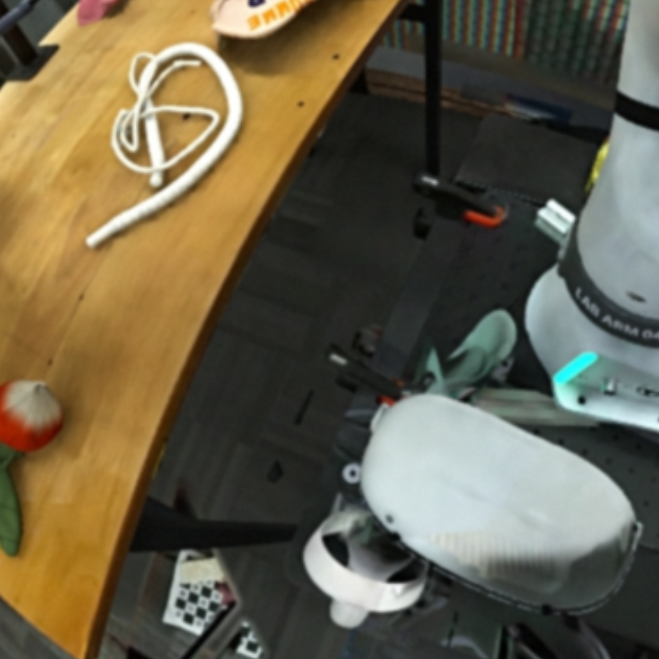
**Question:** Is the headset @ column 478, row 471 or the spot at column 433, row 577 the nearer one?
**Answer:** The headset @ column 478, row 471 is closest.

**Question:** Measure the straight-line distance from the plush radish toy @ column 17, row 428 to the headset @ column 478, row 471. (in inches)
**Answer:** Best guess: 13.6 inches.

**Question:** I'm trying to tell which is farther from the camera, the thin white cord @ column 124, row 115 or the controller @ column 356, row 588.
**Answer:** The more distant is the thin white cord.

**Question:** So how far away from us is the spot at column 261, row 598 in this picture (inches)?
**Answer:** The camera is 44.9 inches from the spot at column 261, row 598.

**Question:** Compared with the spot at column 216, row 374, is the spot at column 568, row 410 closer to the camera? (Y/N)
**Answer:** Y

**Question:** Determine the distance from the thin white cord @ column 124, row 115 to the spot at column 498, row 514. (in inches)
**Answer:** roughly 20.5 inches

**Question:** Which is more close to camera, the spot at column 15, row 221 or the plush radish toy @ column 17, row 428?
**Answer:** That's the plush radish toy @ column 17, row 428.

